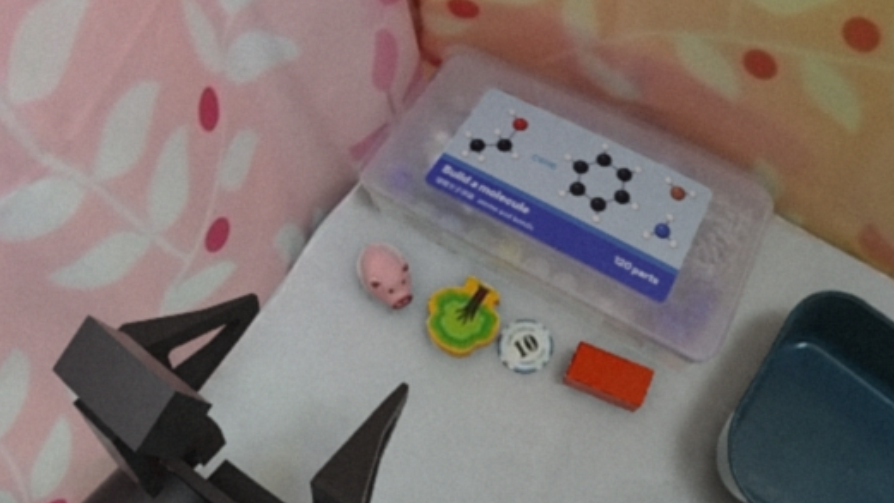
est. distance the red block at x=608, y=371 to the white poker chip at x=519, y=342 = 6.9 cm
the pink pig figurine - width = 3.7 cm
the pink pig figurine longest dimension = 5.3 cm
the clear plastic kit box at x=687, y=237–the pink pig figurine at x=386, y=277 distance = 21.4 cm
